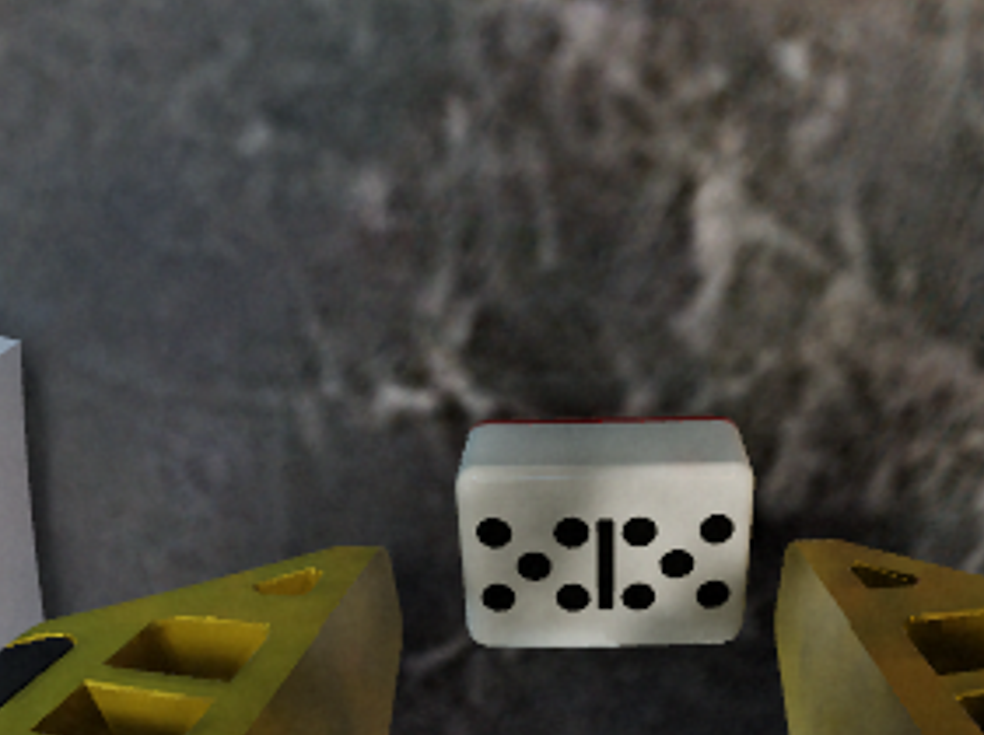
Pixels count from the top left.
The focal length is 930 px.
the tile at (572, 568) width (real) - 28 mm
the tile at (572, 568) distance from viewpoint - 89 mm
